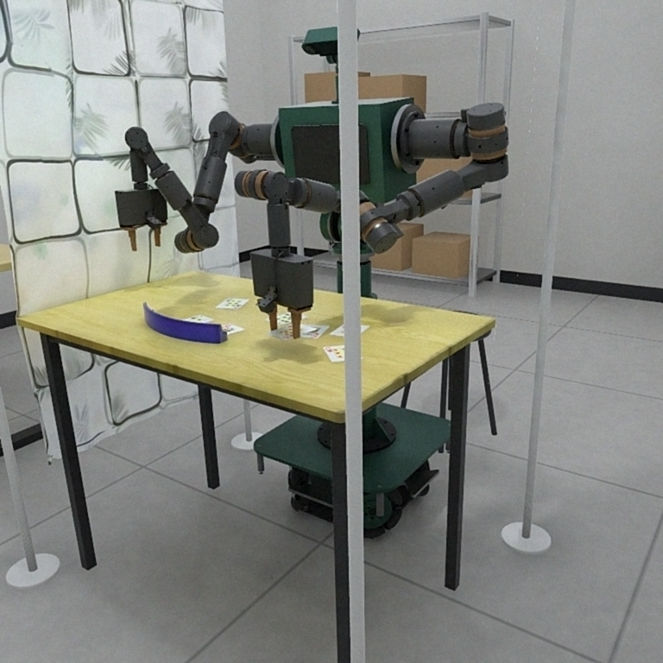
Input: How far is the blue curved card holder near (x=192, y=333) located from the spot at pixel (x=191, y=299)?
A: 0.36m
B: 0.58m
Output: A
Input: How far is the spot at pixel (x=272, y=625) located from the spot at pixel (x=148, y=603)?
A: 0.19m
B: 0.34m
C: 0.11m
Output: B
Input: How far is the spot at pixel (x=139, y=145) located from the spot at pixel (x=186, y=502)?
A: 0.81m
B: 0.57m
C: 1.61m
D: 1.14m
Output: D
